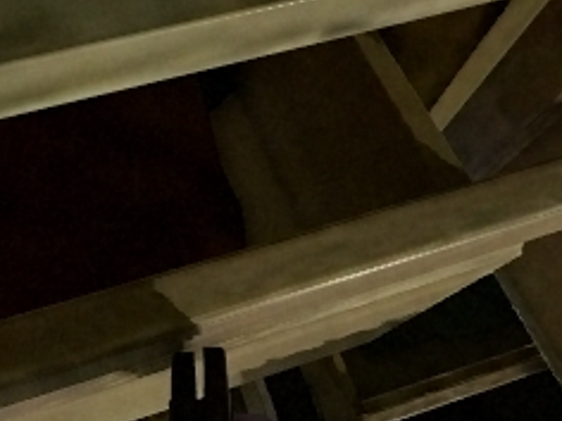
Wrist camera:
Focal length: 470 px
Prompt: How far does the point at (515, 177) lie from the point of view of this shot?
[1] 3.1 in [2] 6.1 in
Response: [2]

Prompt: Which one is more distant from the lens: the point at (386, 193) or the point at (486, 229)?
[1] the point at (386, 193) [2] the point at (486, 229)
Response: [1]

Prompt: Estimate depth: the point at (63, 34).
[1] 7.7 in [2] 4.6 in
Response: [2]

Prompt: Which of these two is further from the camera: the point at (282, 115), the point at (417, 177)?
[1] the point at (417, 177) [2] the point at (282, 115)
Response: [2]

